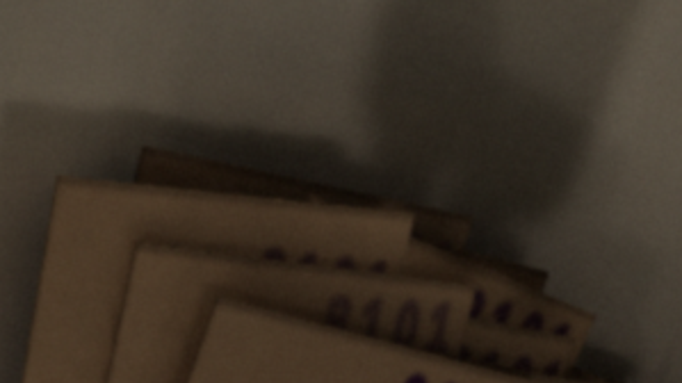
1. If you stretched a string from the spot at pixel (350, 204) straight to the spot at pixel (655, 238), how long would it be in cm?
5.5
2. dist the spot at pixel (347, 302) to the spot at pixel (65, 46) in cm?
4.1
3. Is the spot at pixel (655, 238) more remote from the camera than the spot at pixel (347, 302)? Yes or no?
yes
